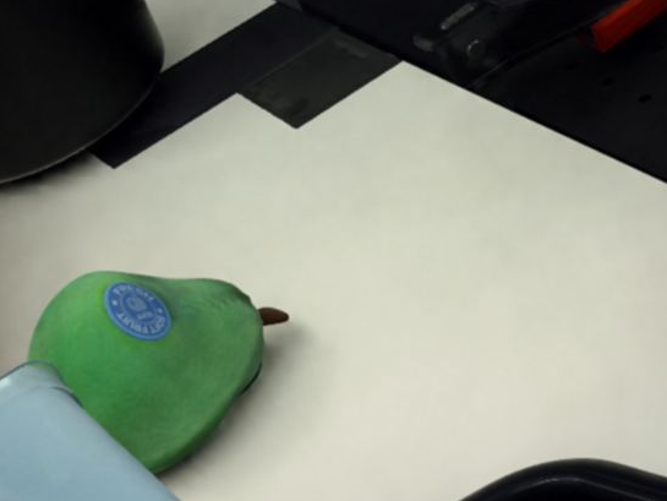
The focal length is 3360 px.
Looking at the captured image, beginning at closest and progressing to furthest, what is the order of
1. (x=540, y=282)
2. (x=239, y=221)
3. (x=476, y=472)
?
1. (x=476, y=472)
2. (x=540, y=282)
3. (x=239, y=221)

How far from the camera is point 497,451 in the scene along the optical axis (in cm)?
105.3

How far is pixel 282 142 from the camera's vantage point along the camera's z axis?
1.27 m

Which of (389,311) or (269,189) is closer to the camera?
(389,311)

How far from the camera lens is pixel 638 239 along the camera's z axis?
3.696ft

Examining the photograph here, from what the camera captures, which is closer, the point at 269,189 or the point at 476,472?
the point at 476,472

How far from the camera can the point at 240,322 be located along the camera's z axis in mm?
1116

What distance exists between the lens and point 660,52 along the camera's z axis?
4.328 feet

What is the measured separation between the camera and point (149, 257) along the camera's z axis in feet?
4.05

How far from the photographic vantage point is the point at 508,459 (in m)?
1.05

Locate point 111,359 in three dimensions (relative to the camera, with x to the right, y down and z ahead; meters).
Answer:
(-0.071, 0.035, 1.079)

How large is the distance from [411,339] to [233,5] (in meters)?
0.30

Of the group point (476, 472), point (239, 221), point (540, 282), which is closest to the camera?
point (476, 472)

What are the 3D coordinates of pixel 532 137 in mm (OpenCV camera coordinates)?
(72, -40, 1209)

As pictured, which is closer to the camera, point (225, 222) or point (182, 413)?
point (182, 413)

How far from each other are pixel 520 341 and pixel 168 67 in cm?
30.8

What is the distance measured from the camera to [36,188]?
4.311 ft

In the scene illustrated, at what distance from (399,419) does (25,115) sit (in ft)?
0.88

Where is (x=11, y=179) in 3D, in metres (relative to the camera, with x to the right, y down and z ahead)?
(-0.125, -0.028, 1.310)

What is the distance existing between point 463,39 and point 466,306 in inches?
7.30

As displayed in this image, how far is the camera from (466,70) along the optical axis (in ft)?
4.24

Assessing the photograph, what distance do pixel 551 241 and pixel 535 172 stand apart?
0.05 meters

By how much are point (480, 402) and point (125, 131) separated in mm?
295
